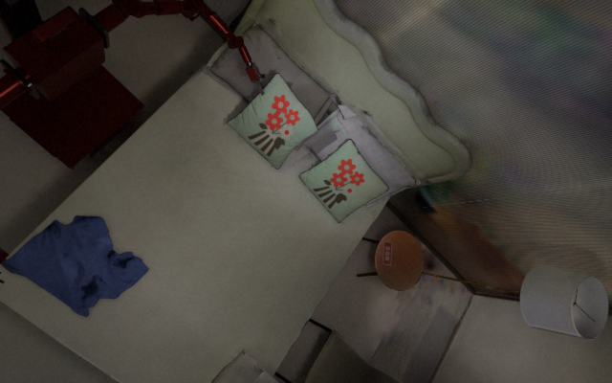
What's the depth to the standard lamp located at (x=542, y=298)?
Around 2.15 m
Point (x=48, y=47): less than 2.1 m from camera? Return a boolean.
True
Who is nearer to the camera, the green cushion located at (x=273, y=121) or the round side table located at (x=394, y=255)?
The green cushion
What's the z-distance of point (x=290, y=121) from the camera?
Around 2.19 m
